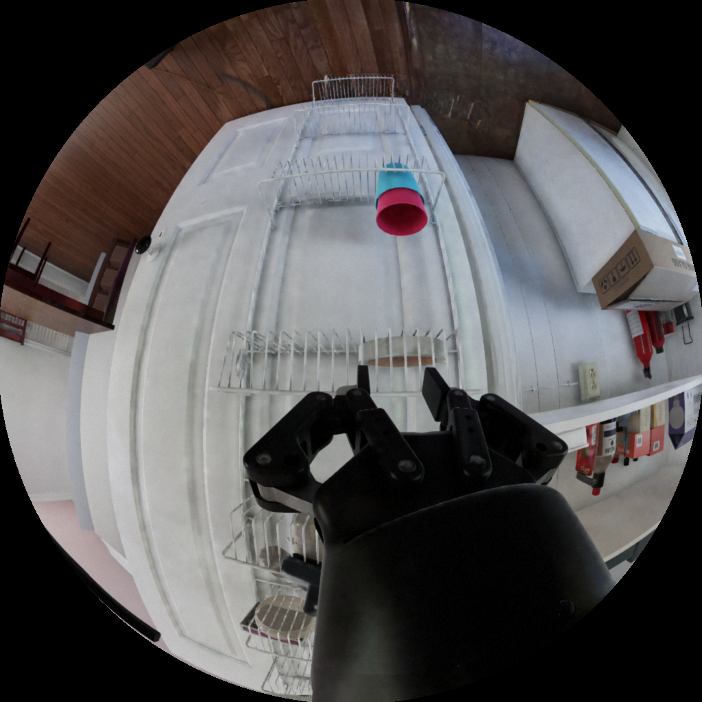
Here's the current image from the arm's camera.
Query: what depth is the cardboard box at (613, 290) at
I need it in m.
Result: 0.395
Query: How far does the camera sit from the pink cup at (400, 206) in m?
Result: 0.355
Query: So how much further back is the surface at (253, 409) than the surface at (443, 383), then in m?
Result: 0.191
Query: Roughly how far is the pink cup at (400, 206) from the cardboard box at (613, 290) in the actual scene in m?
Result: 0.684
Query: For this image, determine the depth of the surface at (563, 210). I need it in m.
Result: 0.555
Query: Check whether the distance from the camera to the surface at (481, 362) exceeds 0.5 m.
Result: Nope
